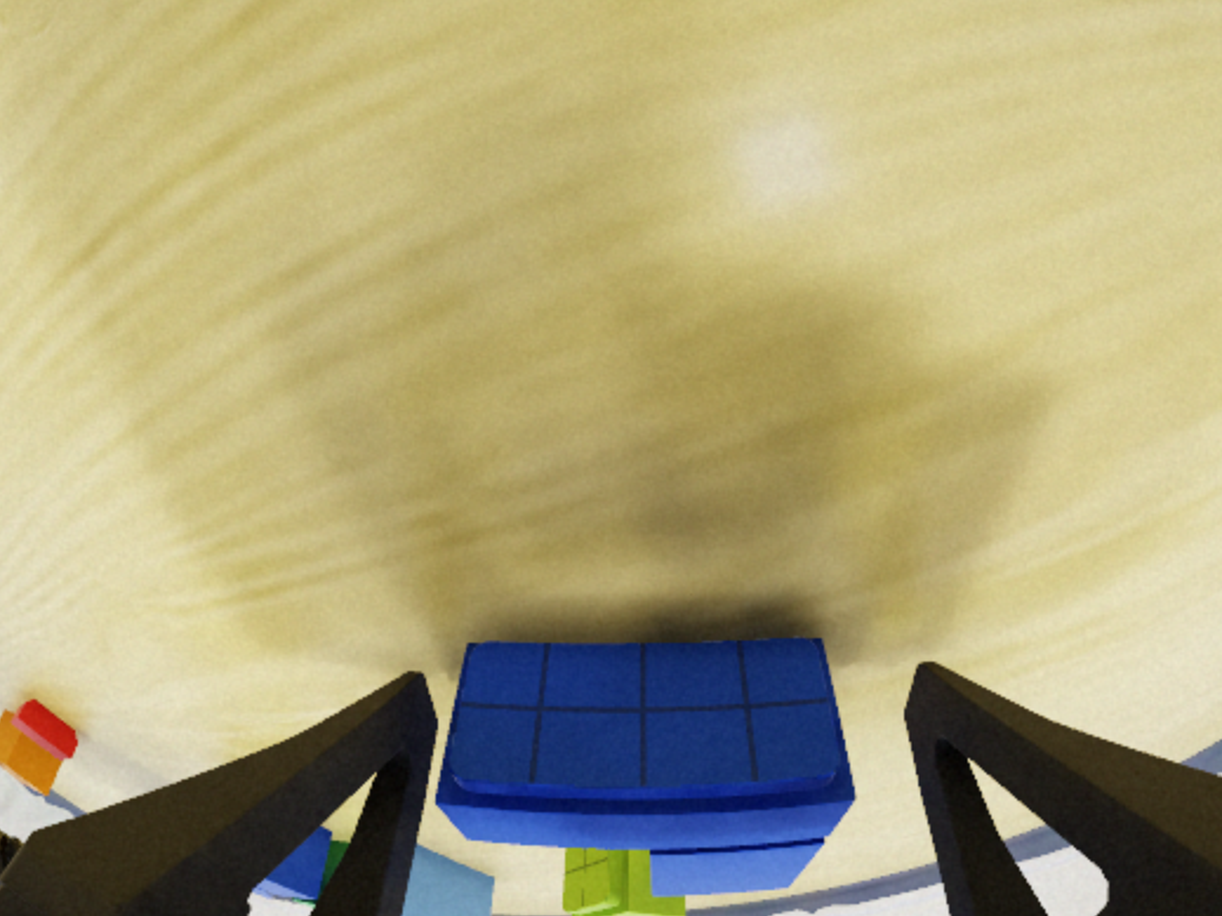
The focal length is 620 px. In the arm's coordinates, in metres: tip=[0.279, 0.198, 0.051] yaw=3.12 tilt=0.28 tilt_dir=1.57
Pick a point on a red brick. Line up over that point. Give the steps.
Red brick: at (57, 733)
Spot straight below the gripper: (671, 677)
Error right in the picture ≈ -0.272 m
Error up in the picture ≈ -0.099 m
Picture right, in the arm's axes = (cos(yaw), sin(yaw)) = (cos(3.12), sin(3.12)) = (-1.000, 0.022)
Picture up, in the arm's axes = (-sin(yaw), cos(yaw)) = (-0.022, -1.000)
Move = error right × picture right + error up × picture up = -0.272 × (-1.000, 0.022) + (-0.099) × (-0.022, -1.000) = (0.274, 0.093) m
Goal = tip + move = (0.279, 0.198) + (0.274, 0.093) = (0.553, 0.291) m
Distance to move = √(0.274² + 0.093²) = 0.289 m
Lined up already (within 0.02 m)? 0.289 ≥ 0.02, so no
